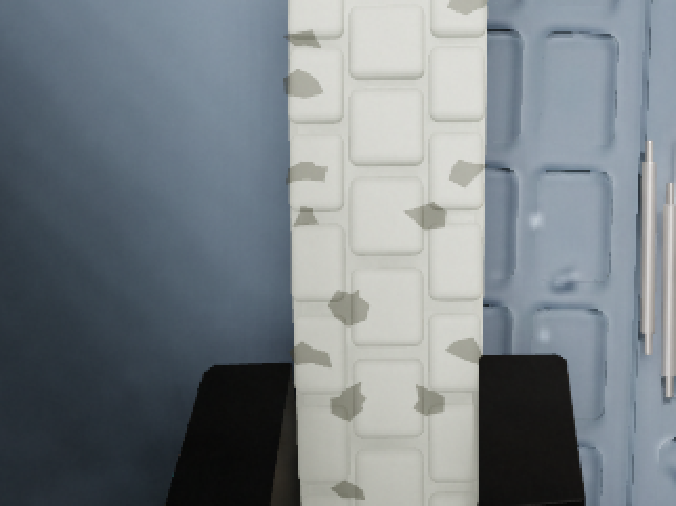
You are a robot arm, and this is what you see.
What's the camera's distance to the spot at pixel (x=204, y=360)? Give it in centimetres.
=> 17.4 centimeters
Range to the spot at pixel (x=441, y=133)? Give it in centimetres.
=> 15.4 centimeters
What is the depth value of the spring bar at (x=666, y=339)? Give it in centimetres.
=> 16.8 centimeters
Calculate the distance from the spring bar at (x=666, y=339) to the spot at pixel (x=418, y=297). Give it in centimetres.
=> 2.9 centimeters
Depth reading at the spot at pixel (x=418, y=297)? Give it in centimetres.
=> 15.2 centimeters
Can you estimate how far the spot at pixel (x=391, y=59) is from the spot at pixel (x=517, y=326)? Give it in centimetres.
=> 3.1 centimeters
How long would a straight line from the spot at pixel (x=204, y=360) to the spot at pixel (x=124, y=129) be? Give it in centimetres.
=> 2.3 centimeters
